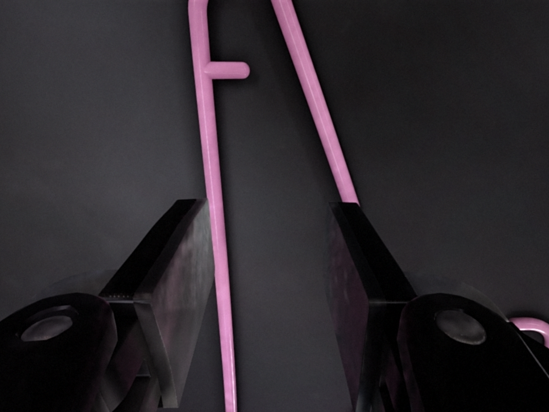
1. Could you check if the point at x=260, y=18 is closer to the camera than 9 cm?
nope
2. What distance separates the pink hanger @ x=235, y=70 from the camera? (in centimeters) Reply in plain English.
Roughly 13 cm from the viewpoint.
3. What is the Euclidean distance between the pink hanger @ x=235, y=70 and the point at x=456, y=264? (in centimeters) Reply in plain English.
Estimated: 15 cm.
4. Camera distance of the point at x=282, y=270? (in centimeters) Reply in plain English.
The camera is 17 cm from the point at x=282, y=270.
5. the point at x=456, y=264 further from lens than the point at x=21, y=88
yep
